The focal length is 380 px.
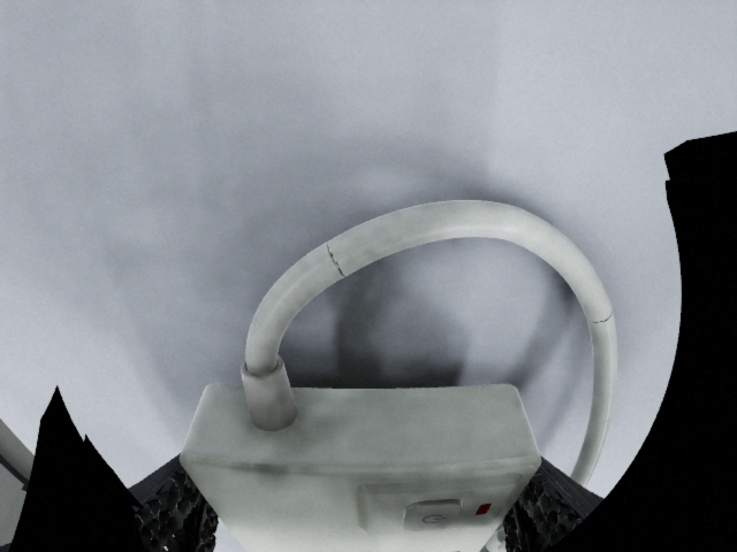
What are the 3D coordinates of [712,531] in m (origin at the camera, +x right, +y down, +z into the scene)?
(0.016, 0.012, 0.010)

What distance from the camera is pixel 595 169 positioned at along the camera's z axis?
0.07 meters

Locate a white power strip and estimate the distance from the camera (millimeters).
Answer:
[372, 461], 75 millimeters

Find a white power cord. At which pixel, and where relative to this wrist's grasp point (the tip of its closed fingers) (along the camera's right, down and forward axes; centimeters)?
(574,269), offset (4.7, -5.5, -2.9)

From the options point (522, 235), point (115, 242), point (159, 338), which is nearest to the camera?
point (522, 235)

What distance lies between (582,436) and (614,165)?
11.4 centimetres

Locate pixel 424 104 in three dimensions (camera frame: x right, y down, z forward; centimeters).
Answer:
(1.1, -3.4, 6.9)

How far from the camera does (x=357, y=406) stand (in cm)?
8.8

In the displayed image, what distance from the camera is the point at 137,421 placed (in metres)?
0.14

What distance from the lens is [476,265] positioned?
8.9cm

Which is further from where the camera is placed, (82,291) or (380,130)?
(82,291)

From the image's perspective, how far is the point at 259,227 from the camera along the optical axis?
8.7cm

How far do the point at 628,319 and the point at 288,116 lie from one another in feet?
0.35

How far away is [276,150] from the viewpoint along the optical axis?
76 millimetres

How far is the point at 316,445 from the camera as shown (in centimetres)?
7.8

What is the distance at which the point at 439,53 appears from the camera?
0.207 ft

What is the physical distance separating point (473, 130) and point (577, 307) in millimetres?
58

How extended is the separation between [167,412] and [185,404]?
0.01 m

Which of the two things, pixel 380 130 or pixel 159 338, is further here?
pixel 159 338
